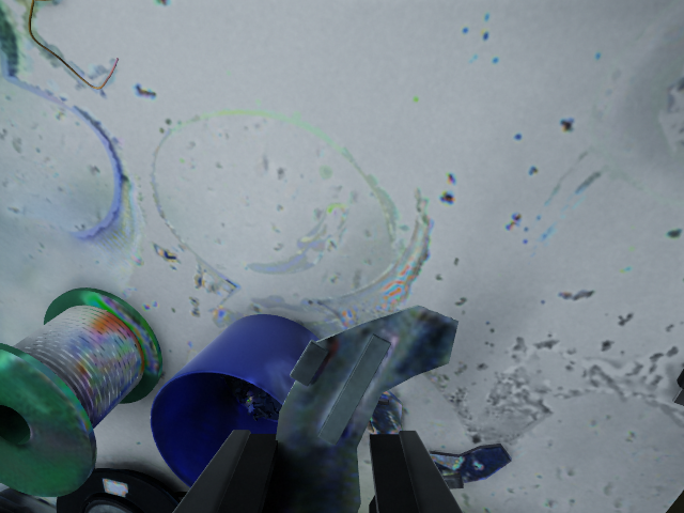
<question>How far is the green spool located at column 84, row 331 located from the grey angular scrap located at column 306, row 446?
a. 0.215 m
b. 0.147 m</question>
<answer>b</answer>
<question>What distance separates pixel column 644, row 407 from pixel column 545, row 274?
a. 0.066 m
b. 0.046 m
c. 0.032 m
d. 0.095 m</question>
<answer>a</answer>
<question>Is the grey angular scrap located at column 306, row 446 nearer to the point the photo was taken from than the green spool located at column 84, row 331?
a. No
b. Yes</question>
<answer>b</answer>
<question>What depth does the camera see pixel column 228, row 41 at?
a. 0.295 m
b. 0.199 m</question>
<answer>b</answer>
